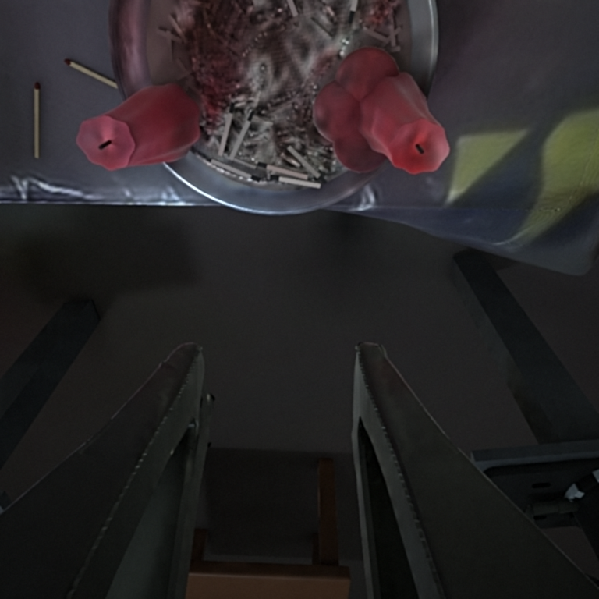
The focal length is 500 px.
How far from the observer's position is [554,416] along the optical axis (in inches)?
18.18

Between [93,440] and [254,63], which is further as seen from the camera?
[254,63]

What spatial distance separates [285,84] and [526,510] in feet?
1.195

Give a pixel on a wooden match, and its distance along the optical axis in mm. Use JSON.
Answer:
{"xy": [37, 123], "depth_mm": 288}

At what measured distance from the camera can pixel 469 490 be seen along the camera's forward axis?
5.9 cm

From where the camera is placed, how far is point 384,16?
0.224 metres

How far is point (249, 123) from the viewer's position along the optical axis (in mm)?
243

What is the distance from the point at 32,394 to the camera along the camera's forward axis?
639 mm

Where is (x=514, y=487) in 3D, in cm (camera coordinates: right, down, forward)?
(17.3, 15.2, 40.6)

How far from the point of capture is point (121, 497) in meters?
0.058

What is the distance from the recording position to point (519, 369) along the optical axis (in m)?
0.525

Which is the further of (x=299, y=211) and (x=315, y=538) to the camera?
(x=315, y=538)

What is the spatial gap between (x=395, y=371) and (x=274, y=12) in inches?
7.85

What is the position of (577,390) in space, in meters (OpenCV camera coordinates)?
(0.268, 0.088, 0.487)

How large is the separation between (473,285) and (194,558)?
2.622ft

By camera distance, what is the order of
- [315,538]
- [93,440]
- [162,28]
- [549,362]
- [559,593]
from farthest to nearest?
[315,538], [549,362], [162,28], [93,440], [559,593]

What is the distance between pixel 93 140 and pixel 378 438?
5.93 inches

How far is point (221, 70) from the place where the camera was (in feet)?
0.777
